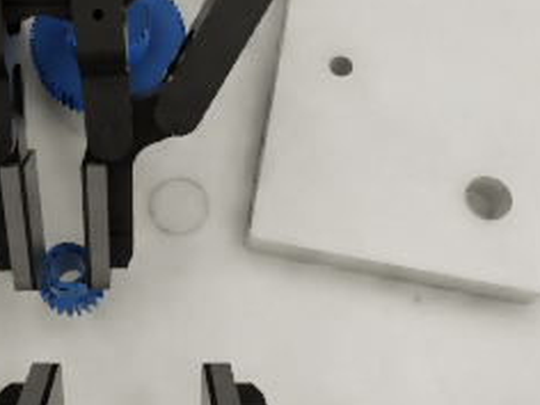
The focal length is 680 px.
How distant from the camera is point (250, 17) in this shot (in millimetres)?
174

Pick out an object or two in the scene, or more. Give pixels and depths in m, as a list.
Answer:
- small blue gear [69,261]: 0.212 m

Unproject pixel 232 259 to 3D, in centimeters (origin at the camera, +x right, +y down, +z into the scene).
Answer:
(-1.4, 2.1, 25.4)

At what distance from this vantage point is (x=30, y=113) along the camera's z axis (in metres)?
0.27

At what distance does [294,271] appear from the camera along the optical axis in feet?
0.84

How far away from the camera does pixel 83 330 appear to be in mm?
235

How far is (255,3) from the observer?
6.82 inches

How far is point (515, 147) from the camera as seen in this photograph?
10.80 inches

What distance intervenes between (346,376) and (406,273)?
0.139ft

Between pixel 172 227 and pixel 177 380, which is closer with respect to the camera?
pixel 177 380

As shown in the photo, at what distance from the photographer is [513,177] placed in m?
0.27

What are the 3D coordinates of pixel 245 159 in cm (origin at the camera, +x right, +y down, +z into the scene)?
(-1.0, -1.6, 27.2)

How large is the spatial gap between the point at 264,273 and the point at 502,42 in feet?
0.43

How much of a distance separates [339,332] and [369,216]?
0.04m

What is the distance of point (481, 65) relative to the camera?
28.7 cm

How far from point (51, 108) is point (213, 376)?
6.08 inches
